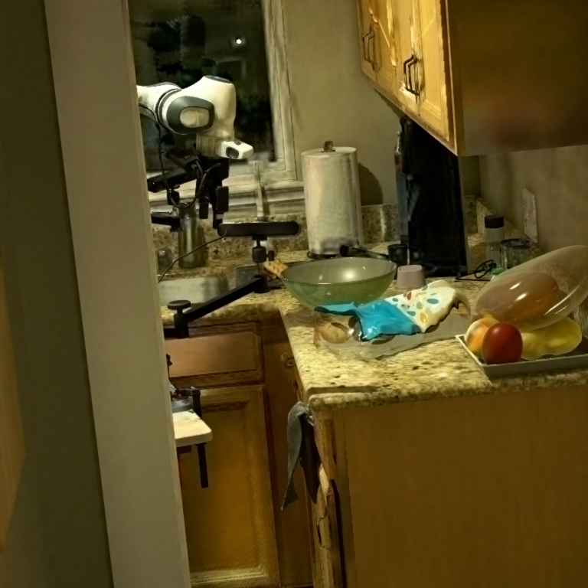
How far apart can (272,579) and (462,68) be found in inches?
68.37

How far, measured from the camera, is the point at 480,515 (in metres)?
3.725

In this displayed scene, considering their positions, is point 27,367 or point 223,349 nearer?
point 27,367

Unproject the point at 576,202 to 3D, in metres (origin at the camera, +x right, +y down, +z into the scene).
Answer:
(0.636, -0.206, 3.900)

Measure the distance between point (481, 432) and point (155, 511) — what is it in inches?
64.33

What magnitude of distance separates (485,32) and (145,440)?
5.406ft

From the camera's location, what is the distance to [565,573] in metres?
3.771

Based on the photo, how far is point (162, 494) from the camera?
2.149 metres

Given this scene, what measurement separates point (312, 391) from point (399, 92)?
3.007ft

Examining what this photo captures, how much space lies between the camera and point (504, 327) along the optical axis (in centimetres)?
361.5

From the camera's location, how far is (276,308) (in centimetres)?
448.2

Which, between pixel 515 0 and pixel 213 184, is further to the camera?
pixel 213 184

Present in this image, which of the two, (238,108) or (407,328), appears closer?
(407,328)

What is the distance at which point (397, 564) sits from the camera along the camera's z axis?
12.254 feet

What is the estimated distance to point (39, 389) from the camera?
212.2 centimetres

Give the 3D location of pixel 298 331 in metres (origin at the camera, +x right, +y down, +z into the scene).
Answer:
(0.012, 0.089, 4.169)

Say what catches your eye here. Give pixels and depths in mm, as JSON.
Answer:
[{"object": "grey towel", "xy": [295, 434], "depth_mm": 3897}, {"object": "paper towel roll", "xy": [340, 223], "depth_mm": 4912}]

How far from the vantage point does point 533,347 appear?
12.112ft
